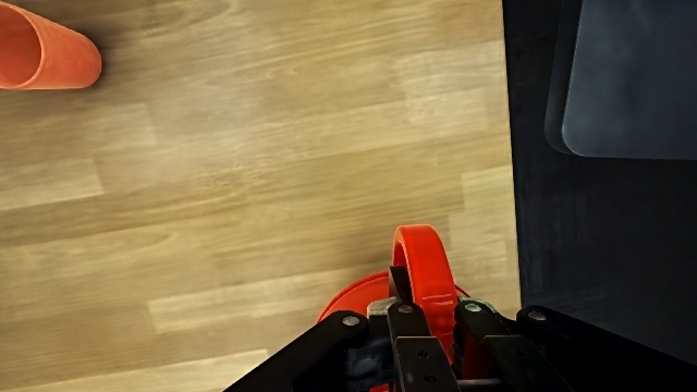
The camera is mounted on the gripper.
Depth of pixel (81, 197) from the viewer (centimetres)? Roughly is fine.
25 cm, roughly.
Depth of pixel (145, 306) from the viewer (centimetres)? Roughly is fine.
27 cm, roughly.
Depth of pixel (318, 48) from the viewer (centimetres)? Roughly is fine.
23 cm, roughly.
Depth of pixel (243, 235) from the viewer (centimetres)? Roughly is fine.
26 cm, roughly.
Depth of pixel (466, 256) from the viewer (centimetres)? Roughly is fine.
26 cm, roughly.
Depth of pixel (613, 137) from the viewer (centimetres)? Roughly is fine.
24 cm, roughly.
